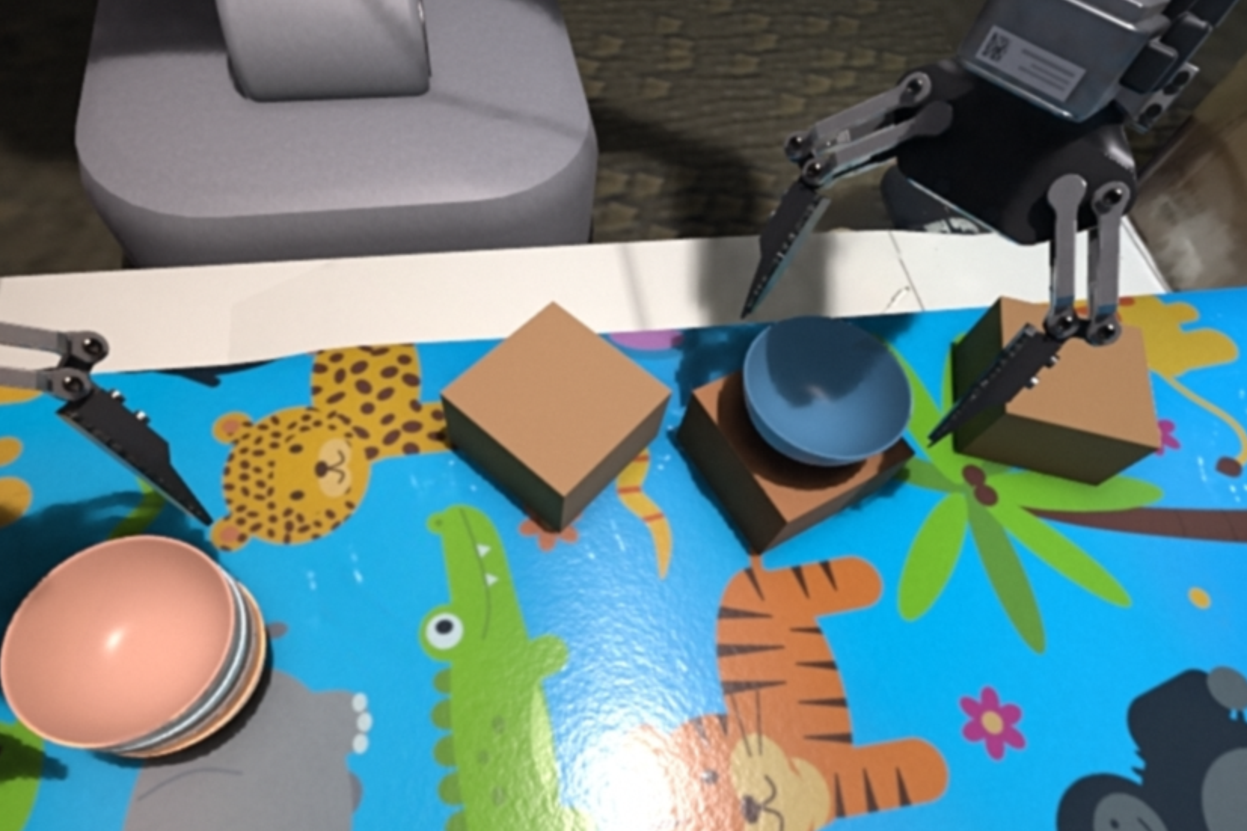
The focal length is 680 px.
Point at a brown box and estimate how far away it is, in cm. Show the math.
Pixel: (552, 412)
Edges: (487, 352), (624, 469)
Apparent span = √((624 - 487)² + (469 - 352)²) = 180 px
True span ≈ 9.2 cm
Depth = focal length · true span / apparent span = 680 · 9.2 / 180 = 34.8 cm
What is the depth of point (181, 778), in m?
0.291
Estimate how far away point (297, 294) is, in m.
0.683
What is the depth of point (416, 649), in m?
0.322
